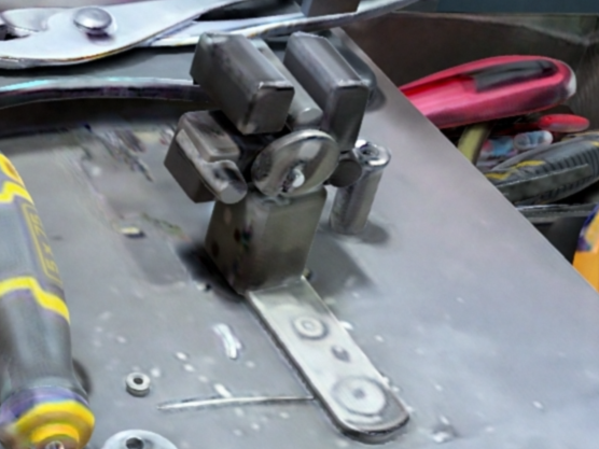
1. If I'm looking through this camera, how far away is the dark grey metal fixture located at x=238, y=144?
0.457 m.
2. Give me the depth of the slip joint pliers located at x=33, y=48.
0.532 m.
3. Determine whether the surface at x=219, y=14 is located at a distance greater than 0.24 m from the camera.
Yes.
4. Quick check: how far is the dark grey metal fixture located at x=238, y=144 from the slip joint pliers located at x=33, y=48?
0.107 m.
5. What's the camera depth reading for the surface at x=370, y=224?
0.522 m.
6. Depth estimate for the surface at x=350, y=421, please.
0.442 m.
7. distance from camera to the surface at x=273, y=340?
0.467 m.
